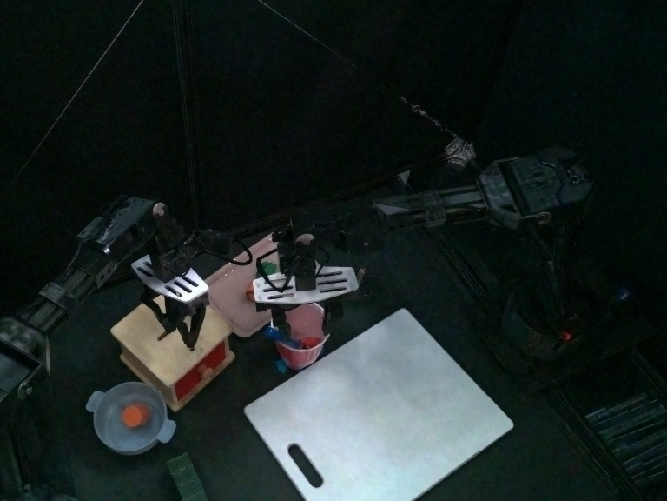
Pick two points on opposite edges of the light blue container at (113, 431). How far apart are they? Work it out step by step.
Actual size ≈ 12.0 cm
Opposite edges: (95, 432), (164, 402)
Size in the image = √((164 − 95)² + (432 − 402)²) = 75 px
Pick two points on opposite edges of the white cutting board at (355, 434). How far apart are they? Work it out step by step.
Actual size ≈ 36.2 cm
Opposite edges: (291, 480), (458, 363)
Size in the image = √((458 − 291)² + (480 − 363)²) = 204 px
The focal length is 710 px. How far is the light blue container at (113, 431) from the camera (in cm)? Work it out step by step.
Depth = focal length × actual size / size in the image = 710 × 12.0 / 75 = 113.6 cm
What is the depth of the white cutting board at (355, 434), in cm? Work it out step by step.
Depth = focal length × actual size / size in the image = 710 × 36.2 / 204 = 126.0 cm
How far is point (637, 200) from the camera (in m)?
1.22
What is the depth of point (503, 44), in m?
1.29
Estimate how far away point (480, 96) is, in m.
1.39
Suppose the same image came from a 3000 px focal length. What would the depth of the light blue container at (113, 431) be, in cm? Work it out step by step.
Depth = focal length × actual size / size in the image = 3000 × 12.0 / 75 = 480.0 cm
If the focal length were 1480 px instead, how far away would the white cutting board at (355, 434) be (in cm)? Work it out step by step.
Depth = focal length × actual size / size in the image = 1480 × 36.2 / 204 = 262.6 cm
